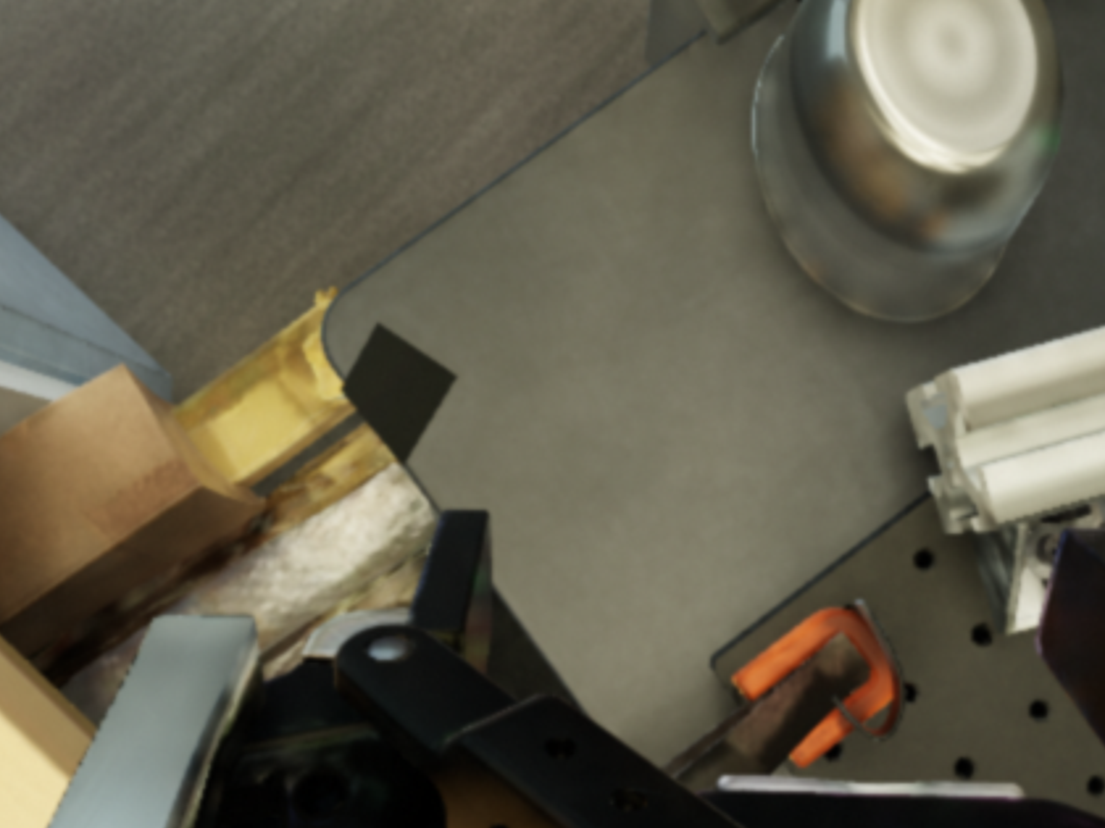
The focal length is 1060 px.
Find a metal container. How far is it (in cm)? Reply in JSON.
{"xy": [969, 88], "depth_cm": 23.9}
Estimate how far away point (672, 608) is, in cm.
29.5
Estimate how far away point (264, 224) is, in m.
1.035
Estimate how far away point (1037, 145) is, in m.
0.242
